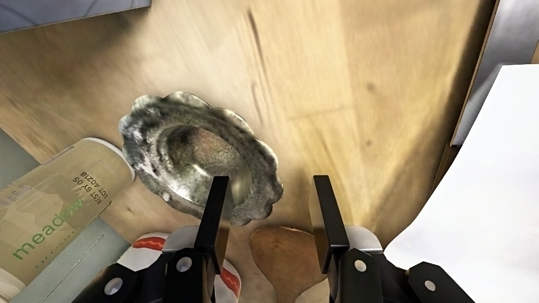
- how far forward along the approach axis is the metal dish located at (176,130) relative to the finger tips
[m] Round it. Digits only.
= 0.03
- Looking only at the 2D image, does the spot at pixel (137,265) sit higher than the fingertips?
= no
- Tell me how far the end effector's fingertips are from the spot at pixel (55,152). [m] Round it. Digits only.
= 0.20
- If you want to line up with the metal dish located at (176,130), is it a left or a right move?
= left
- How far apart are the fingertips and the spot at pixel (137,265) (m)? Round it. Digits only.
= 0.17
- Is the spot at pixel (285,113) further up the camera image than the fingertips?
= yes
